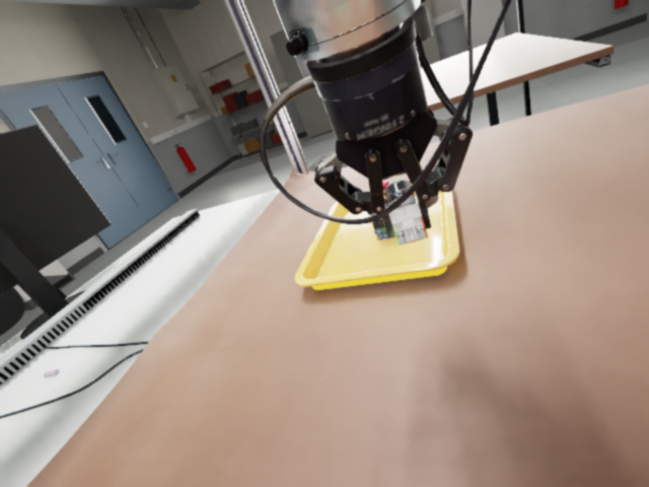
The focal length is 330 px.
Camera-to-pixel (494,65) range? (in centimetres)
Answer:
Its depth is about 177.6 cm.
Compare the depth of pixel (296,41) and pixel (5,175). Which is farther?
Answer:
Pixel (5,175) is deeper.
Say which is more distant from the camera: pixel (529,351) or pixel (301,191).
Answer:
Pixel (301,191) is the more distant one.
